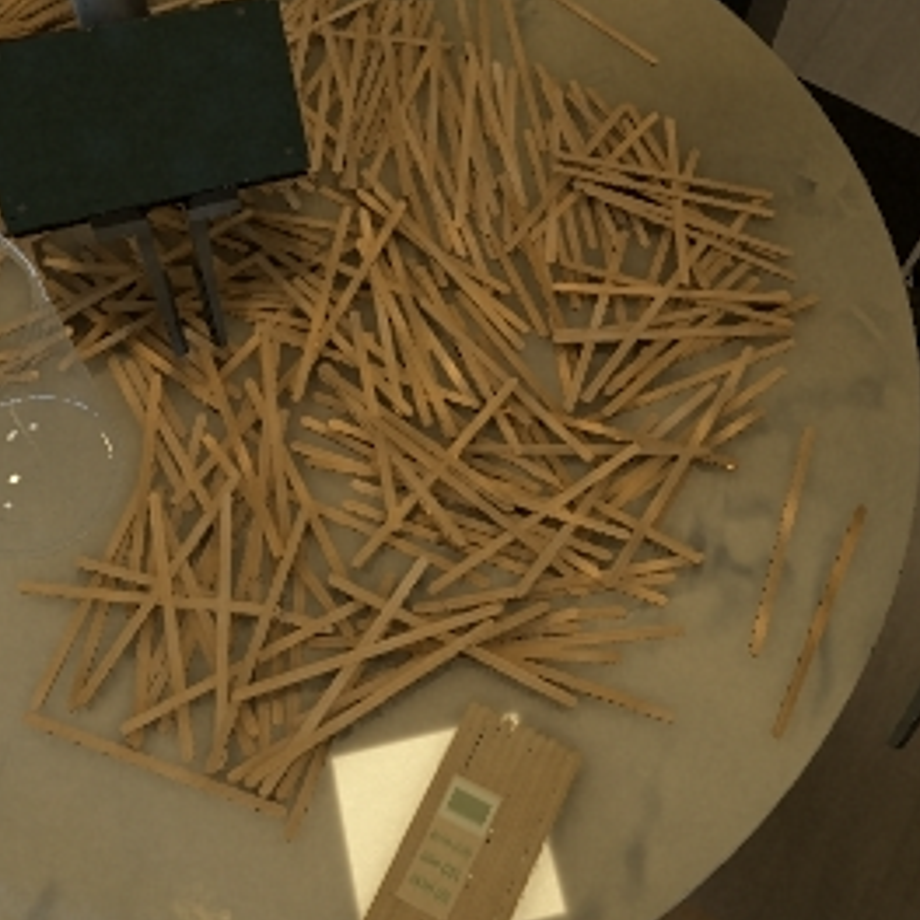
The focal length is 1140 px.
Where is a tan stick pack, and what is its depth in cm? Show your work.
Pixel: (466, 862)
Edges: (395, 850), (517, 910)
Apparent size = sqrt((517 - 395)^2 + (910 - 850)^2) = 136 px
Physical size: about 6.0 cm
Distance from the camera = focal length * physical size / apparent size = 1140 * 6.0 / 136 = 50.3 cm
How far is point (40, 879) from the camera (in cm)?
52.1
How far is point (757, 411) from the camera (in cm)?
63.2
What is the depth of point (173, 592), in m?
0.58
